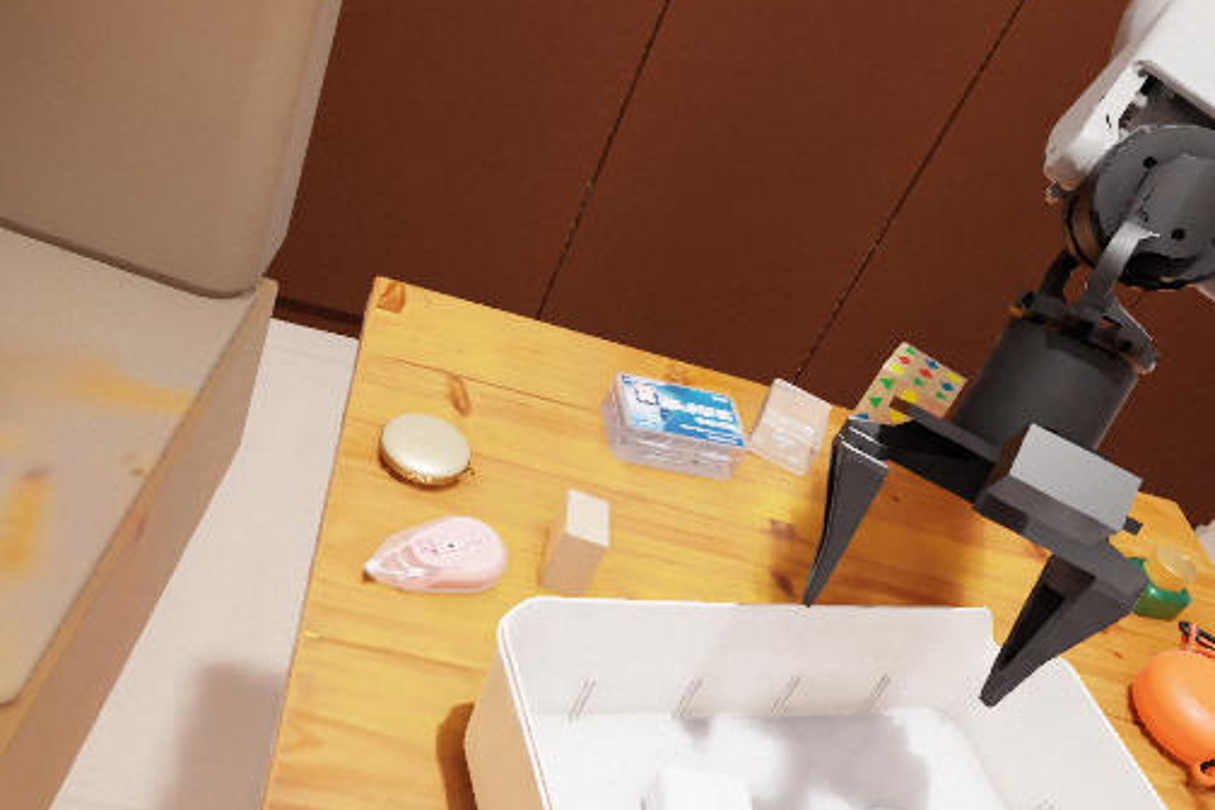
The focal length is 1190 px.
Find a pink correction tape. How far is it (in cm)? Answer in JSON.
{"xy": [432, 567], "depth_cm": 63.1}
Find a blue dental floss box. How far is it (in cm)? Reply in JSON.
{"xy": [685, 418], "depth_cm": 78.6}
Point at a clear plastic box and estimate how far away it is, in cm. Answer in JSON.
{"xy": [779, 427], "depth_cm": 82.0}
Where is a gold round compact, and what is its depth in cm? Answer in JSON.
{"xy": [413, 437], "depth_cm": 70.6}
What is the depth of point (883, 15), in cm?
157.9
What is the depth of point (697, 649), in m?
0.59
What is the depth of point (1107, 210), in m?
0.48
